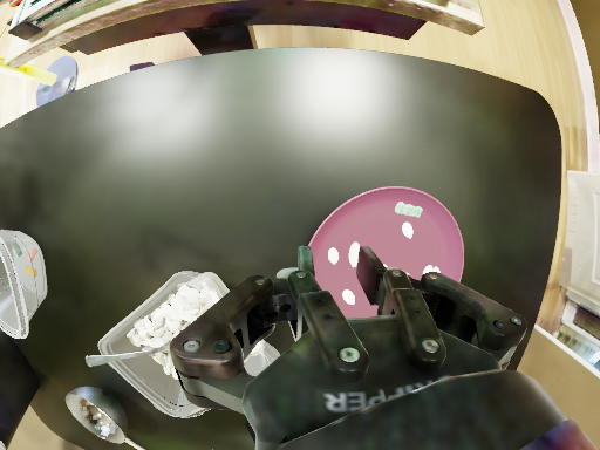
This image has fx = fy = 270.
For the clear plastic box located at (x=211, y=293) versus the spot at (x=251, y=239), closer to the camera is the clear plastic box located at (x=211, y=293).
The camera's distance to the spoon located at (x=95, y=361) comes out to 20.5 cm.
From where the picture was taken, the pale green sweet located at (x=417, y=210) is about 25.5 cm away.
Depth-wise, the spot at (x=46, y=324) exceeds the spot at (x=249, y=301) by 18.1 cm.
